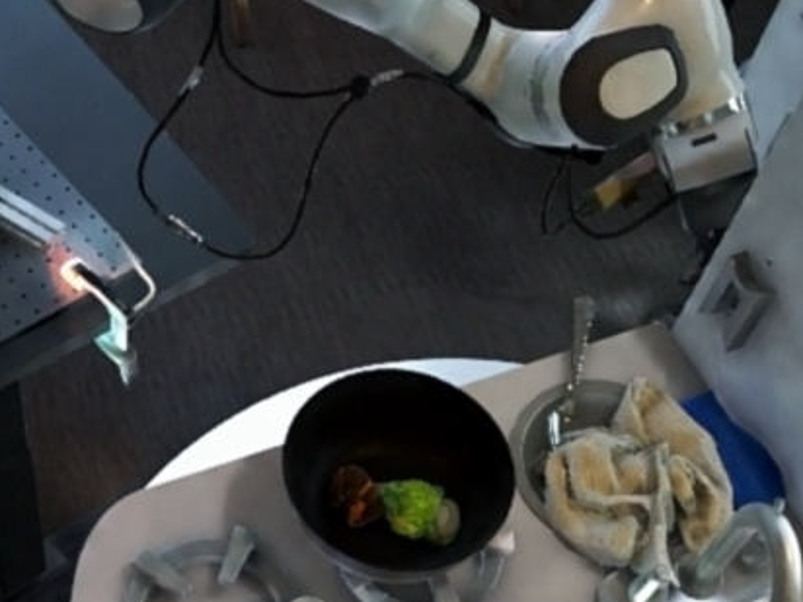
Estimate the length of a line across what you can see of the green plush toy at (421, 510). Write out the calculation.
True size ≈ 6.1 cm
Opposite edges: (382, 501), (459, 520)
Size in the image = √((459 − 382)² + (520 − 501)²) = 79 px
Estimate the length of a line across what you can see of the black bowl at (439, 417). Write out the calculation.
True size ≈ 16.8 cm
Opposite edges: (314, 391), (475, 553)
Size in the image = √((475 − 314)² + (553 − 391)²) = 228 px
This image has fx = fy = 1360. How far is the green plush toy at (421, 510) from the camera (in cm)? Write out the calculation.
Distance = focal length × true size / size in the image = 1360 × 6.1 / 79 = 105.0 cm
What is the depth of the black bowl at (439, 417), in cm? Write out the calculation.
Distance = focal length × true size / size in the image = 1360 × 16.8 / 228 = 100.2 cm
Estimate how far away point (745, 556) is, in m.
1.043
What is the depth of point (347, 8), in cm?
101.3
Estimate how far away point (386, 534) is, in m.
1.021
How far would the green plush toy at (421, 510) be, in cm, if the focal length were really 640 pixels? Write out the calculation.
Distance = focal length × true size / size in the image = 640 × 6.1 / 79 = 49.4 cm
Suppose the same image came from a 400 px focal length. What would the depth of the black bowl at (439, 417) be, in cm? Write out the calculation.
Distance = focal length × true size / size in the image = 400 × 16.8 / 228 = 29.5 cm
